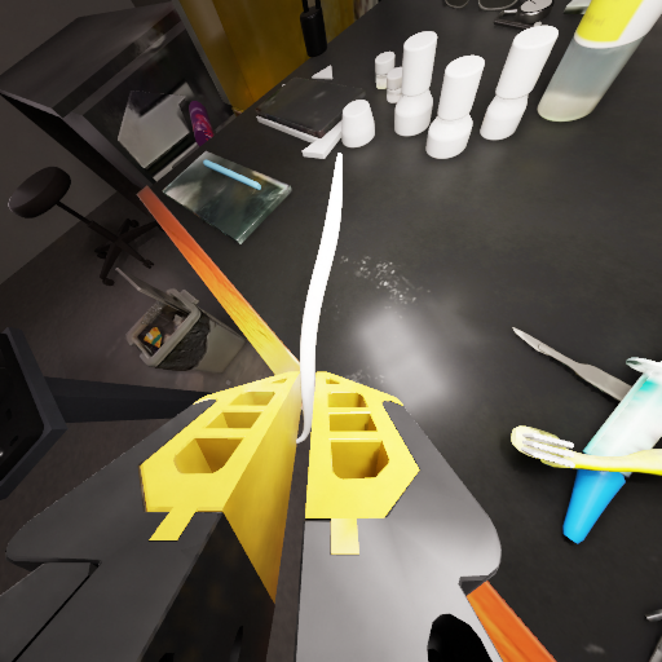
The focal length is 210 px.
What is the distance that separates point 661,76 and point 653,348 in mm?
280

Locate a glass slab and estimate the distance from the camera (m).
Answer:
[223, 207], 0.271 m

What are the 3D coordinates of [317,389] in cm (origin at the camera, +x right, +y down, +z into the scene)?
(-0.4, 1.9, 7.0)

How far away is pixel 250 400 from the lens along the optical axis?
0.071 meters

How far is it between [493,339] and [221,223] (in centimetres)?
30.8

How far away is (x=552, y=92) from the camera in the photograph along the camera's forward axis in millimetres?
198

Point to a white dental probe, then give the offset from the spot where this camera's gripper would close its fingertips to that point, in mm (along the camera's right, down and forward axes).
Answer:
(307, 374), offset (0, -4, -5)

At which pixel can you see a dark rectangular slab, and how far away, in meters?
[317, 119], 0.274 meters

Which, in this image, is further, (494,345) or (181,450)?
(494,345)

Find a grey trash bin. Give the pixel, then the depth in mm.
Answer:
(212,344), 951 mm

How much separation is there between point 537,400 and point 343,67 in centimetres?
51.7

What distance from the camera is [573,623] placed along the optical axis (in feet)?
0.342

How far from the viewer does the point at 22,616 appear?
2.0cm

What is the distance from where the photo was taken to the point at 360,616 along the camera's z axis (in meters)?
0.022

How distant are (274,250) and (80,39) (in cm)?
171.1

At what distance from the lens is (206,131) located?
0.710 metres

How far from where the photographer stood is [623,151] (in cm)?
18.2

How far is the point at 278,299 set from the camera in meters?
0.211

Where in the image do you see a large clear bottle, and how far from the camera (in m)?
(616, 43), 0.160 m

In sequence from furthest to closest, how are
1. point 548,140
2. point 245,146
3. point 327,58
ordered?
point 327,58 > point 245,146 > point 548,140

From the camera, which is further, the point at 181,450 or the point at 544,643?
the point at 544,643

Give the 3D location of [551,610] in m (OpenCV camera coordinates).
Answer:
(0.111, 0.141, 0.107)
